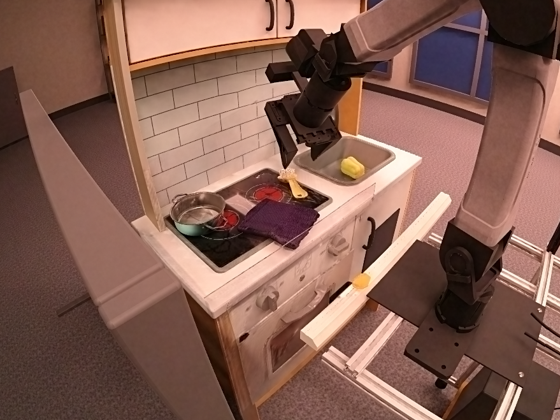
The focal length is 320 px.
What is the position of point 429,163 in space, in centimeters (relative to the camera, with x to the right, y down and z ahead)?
(108.2, -33.7, 215.9)

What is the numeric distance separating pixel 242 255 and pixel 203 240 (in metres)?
0.08

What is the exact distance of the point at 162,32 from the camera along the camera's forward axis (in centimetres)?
41.0

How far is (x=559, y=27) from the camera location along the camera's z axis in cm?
16.0

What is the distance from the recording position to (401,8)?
28.3 cm

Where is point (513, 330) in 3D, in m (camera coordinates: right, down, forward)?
(0.326, 0.169, 0.349)

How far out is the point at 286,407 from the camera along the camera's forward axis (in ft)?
2.83

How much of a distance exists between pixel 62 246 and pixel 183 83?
56.31 inches

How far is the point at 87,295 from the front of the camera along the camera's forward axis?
1.19 m

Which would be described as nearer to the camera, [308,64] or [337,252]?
[308,64]

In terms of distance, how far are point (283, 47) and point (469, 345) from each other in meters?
0.67

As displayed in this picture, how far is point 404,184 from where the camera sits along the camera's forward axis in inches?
31.03

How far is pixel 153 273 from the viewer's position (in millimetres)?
156

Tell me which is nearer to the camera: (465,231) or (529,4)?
(529,4)

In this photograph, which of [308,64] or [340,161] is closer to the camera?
[308,64]

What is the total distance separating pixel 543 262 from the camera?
1.547 ft

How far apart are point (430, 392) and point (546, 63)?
102.4 centimetres
